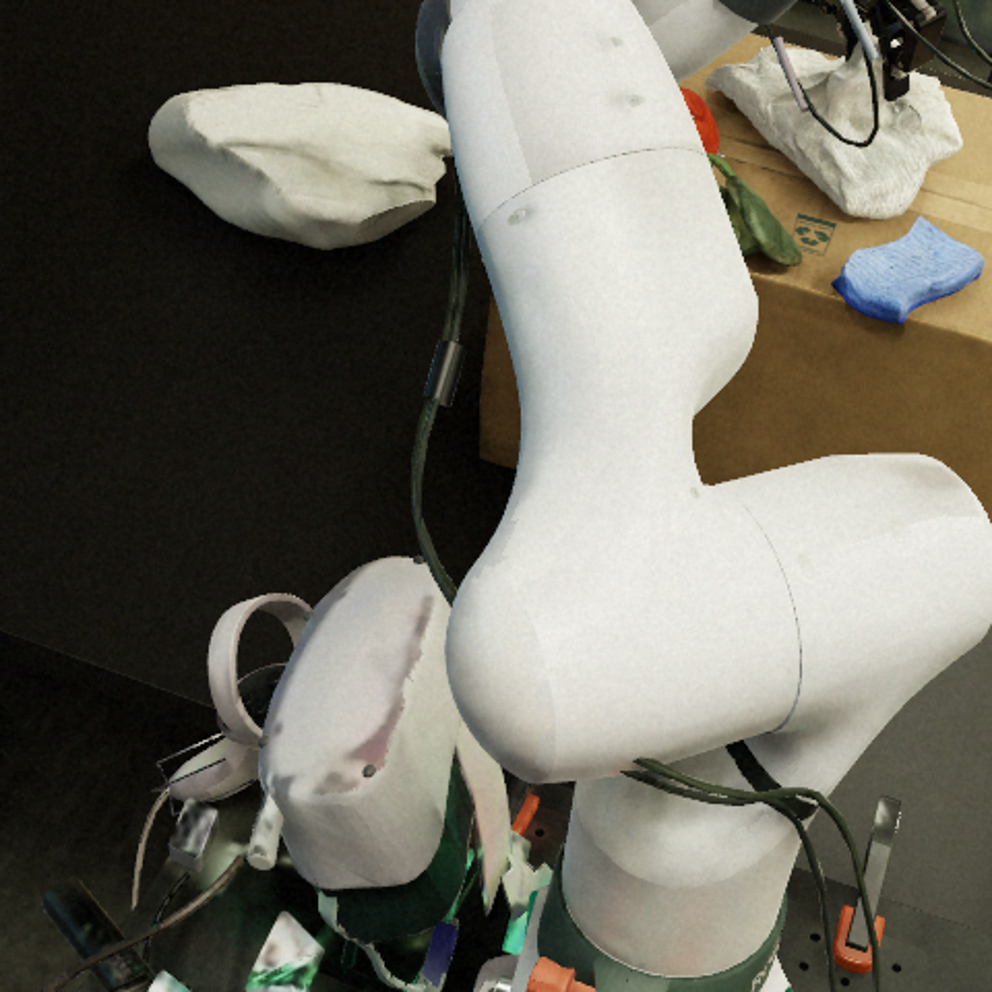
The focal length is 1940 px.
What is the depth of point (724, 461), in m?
1.576
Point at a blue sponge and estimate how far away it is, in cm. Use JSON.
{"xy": [885, 267], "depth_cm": 144.1}
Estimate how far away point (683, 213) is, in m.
0.825
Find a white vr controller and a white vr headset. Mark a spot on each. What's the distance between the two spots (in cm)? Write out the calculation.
White vr controller: at (236, 699), depth ≈ 110.3 cm
White vr headset: at (385, 823), depth ≈ 97.4 cm
Difference across the image ≈ 11.4 cm
Depth difference = 110.3 - 97.4 = 12.9 cm
Distance = √(difference across the image² + depth difference²) = √(11.4² + 12.9²) = 17.2 cm
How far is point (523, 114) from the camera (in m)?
0.827
